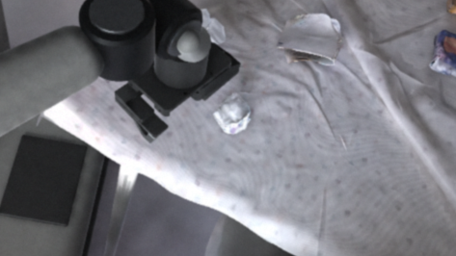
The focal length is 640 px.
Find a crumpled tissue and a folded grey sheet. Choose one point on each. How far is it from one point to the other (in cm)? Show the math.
Crumpled tissue: pixel (233, 111), depth ~ 89.1 cm
Folded grey sheet: pixel (309, 40), depth ~ 96.0 cm
Gap in the image plane ~ 16.2 cm
Depth gap = 96.0 - 89.1 = 6.9 cm
Total distance = sqrt(gap in the image plane**2 + depth gap**2) = sqrt(16.2**2 + 6.9**2) = 17.6 cm
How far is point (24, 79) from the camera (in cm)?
50.0
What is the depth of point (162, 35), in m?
0.569
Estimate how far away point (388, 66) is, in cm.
97.7
